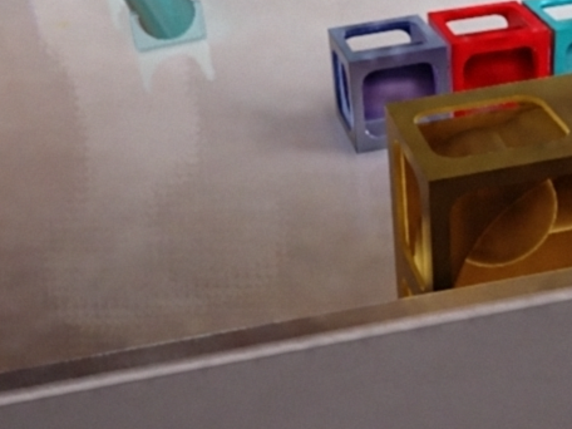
**camera to the point at (211, 269) distance pls**
35.5cm.

**How far off is the point at (8, 121) from whoever took this picture?**
49.5cm.

**Distance from camera: which is greater, the purple cube @ (374, 75) or the point at (323, 428)?**
The purple cube @ (374, 75).

**Estimate the distance between the camera and the point at (200, 62).**
53.8cm.

**Please report the distance between the lens and the point at (158, 257).**
36.6cm.

**The point at (568, 350) — depth?**
22.6cm.

**What's the spatial distance between the point at (158, 257) and the purple cube @ (374, 75)?**
12.7cm.

**Give me the range from the camera to the point at (498, 368).**
22.5cm.

